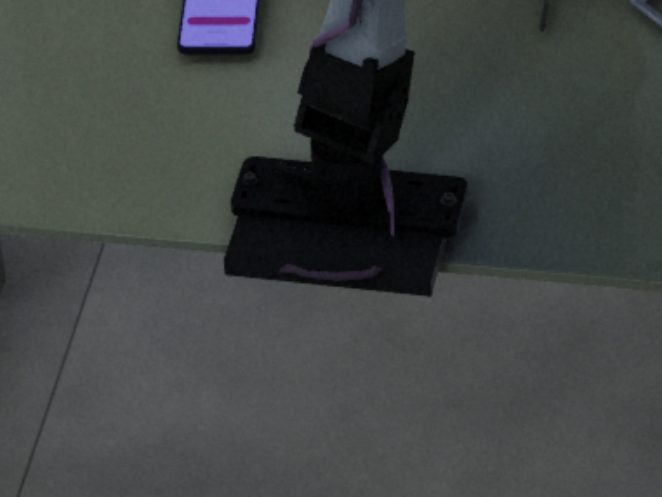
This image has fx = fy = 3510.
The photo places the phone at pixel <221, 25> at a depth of 3.25 m.
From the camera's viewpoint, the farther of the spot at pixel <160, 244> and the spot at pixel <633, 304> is the spot at pixel <633, 304>.
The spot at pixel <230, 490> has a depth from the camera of 3.87 m.
